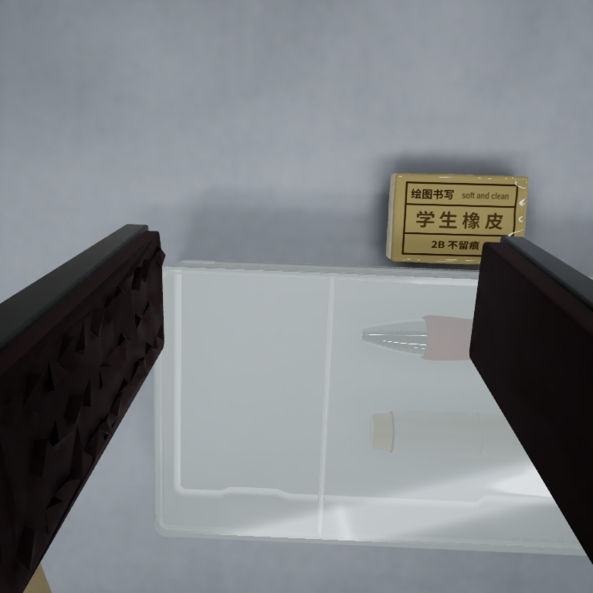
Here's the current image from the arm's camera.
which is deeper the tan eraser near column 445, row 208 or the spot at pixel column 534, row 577 the spot at pixel column 534, row 577
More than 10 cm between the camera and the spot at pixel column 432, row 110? yes
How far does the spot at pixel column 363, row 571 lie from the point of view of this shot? ~18.3 cm
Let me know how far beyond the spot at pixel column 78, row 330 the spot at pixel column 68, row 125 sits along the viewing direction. ~10.0 cm
